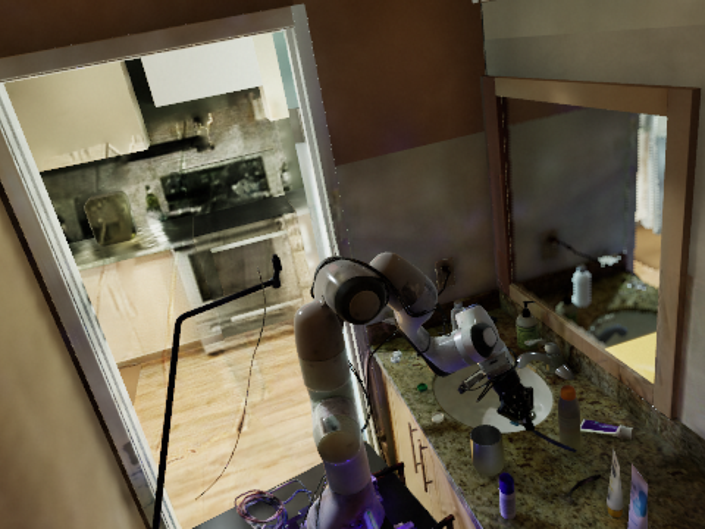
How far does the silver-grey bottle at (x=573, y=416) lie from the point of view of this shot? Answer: I'd say 4.5 ft.
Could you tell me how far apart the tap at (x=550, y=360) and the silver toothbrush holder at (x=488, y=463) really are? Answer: Around 1.6 ft.
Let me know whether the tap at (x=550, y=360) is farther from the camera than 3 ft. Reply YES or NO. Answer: YES.
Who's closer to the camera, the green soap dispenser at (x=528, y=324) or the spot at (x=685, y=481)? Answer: Closer: the spot at (x=685, y=481)
